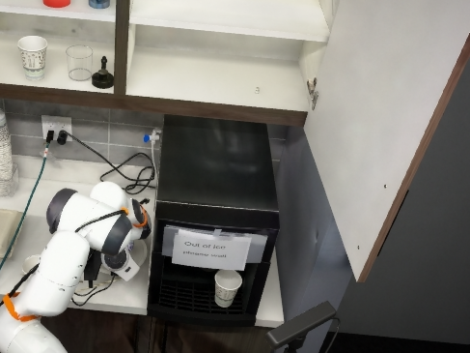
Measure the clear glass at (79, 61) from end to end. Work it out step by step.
Actual size ≈ 11.3 cm
Endpoints: (79, 45), (79, 80)
Size in pixels = 80 − 45 = 35 px
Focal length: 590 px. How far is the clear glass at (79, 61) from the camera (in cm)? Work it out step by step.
Distance = focal length × actual size / size in pixels = 590 × 11.3 / 35 = 190.5 cm
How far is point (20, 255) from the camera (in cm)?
212.9
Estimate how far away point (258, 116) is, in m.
1.81
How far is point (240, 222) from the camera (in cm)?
172.0
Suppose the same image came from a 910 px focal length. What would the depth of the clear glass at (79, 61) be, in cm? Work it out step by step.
Distance = focal length × actual size / size in pixels = 910 × 11.3 / 35 = 293.8 cm
